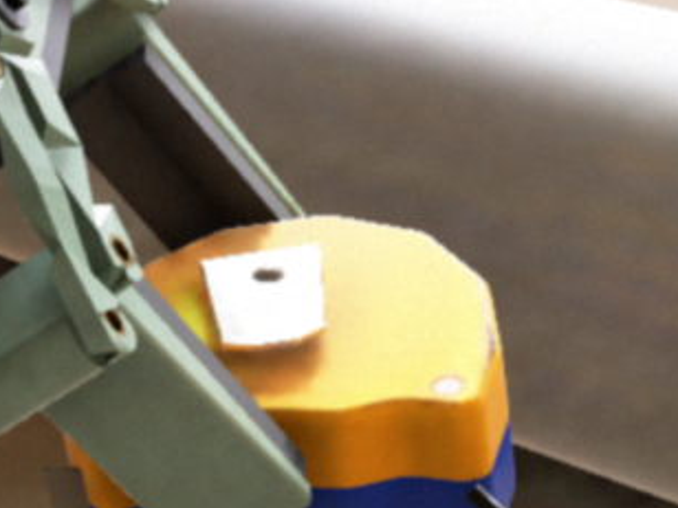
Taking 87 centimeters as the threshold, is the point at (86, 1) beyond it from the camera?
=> Nope.
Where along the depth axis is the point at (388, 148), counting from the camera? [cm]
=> ~57 centimeters.
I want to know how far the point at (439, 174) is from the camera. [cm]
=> ~56 centimeters.
